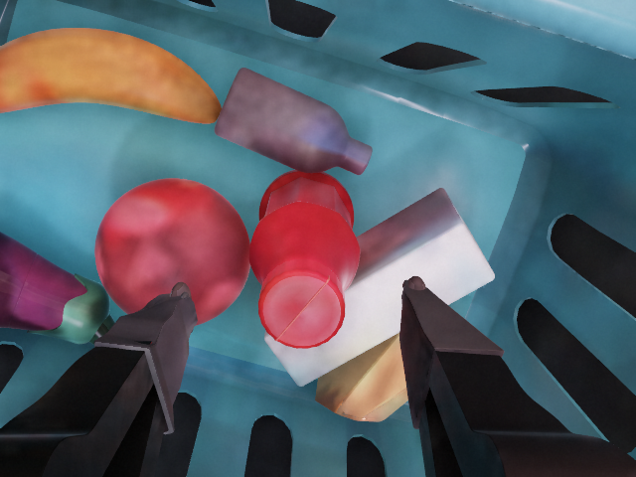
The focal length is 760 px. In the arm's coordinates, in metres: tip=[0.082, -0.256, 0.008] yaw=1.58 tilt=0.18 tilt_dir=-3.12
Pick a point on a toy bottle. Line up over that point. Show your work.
Toy bottle: at (268, 105)
Where the gripper would land: (304, 209)
Gap right in the picture ~ -0.009 m
Gap up in the picture ~ 0.037 m
Picture right, in the arm's axes = (cos(yaw), sin(yaw)) = (cos(1.58), sin(1.58)) = (-0.009, 1.000)
Picture up, in the arm's axes = (-sin(yaw), cos(yaw)) = (-1.000, -0.009)
Move = gap right * picture right + gap up * picture up = -0.009 * (-0.009, 1.000) + 0.037 * (-1.000, -0.009) = (-0.037, -0.009) m
New position = tip + move = (0.082, -0.256) + (-0.037, -0.009) = (0.045, -0.265) m
Length of the move = sqrt((-0.037)**2 + (-0.009)**2) = 0.038 m
Lined up before the move (within 0.02 m)? 0.038 >= 0.02, so no
